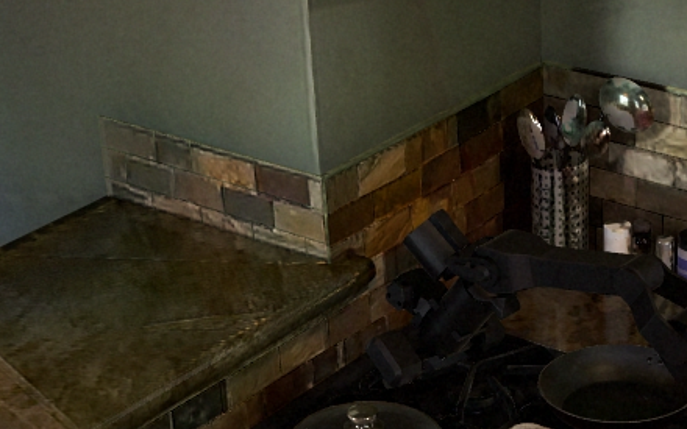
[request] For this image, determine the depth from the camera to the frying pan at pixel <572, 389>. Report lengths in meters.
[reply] 2.59 meters
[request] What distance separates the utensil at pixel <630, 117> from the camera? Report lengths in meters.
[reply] 2.90 meters
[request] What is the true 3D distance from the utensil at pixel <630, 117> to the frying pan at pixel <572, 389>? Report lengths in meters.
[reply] 0.49 meters
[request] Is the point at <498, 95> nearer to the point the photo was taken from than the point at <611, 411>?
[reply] no
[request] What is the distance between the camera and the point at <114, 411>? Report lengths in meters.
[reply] 2.40 meters
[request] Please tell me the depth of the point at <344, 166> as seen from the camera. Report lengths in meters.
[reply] 2.71 meters
